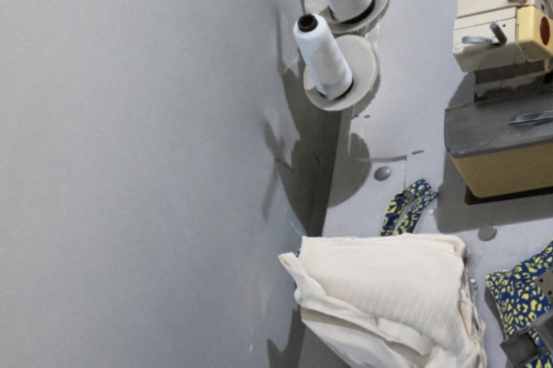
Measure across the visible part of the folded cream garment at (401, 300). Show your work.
Physical size ≈ 21.4 cm
Edge pixels: (296, 300), (474, 300)
Size in the image = 474 - 296 = 178 px
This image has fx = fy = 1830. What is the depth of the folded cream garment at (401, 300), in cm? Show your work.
Depth = focal length * physical size / size in the image = 1830 * 21.4 / 178 = 220.0 cm
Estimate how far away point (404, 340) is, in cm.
217.0
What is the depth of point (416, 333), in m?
2.174
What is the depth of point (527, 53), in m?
2.226
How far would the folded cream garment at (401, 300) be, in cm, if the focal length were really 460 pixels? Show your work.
Depth = focal length * physical size / size in the image = 460 * 21.4 / 178 = 55.3 cm
